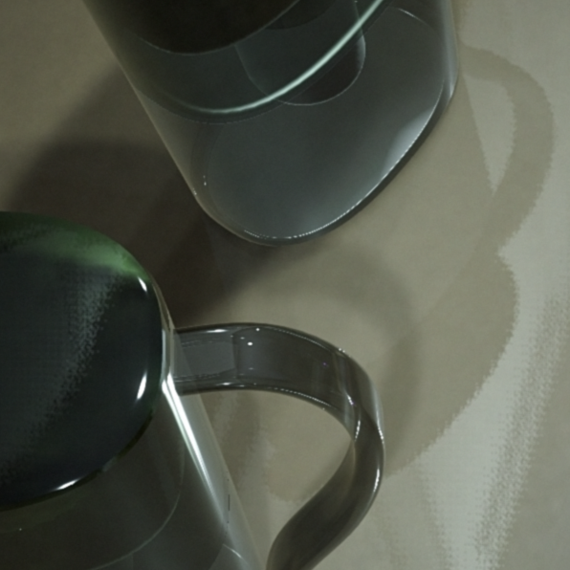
Q1. How much distance lies between the spot at pixel [397, 263] and the spot at pixel [474, 190], point to point (meters)? A rough figure will do.
A1. 0.05 metres.

Q2. Depth reading at the spot at pixel [46, 434] (meters)? A rough figure will do.
A2. 0.72 metres.

Q3. Estimate how far from the lens the spot at pixel [397, 263] is. (in meters) A rough figure will do.
A3. 1.01 metres.

Q4. How far apart, point to point, are the spot at pixel [488, 238] and the spot at pixel [35, 84] (meters)? A rough figure will do.
A4. 0.23 metres.

Q5. I want to know how far the spot at pixel [35, 84] is from the camera. (in meters) A rough figure will do.
A5. 1.09 metres.

Q6. Please report the distance between the lens and the spot at pixel [483, 194]. (in meters) A rough figure will do.
A6. 1.02 metres.

Q7. distance from camera to the spot at pixel [474, 190] (meters)? A rough figure will do.
A7. 1.02 metres.

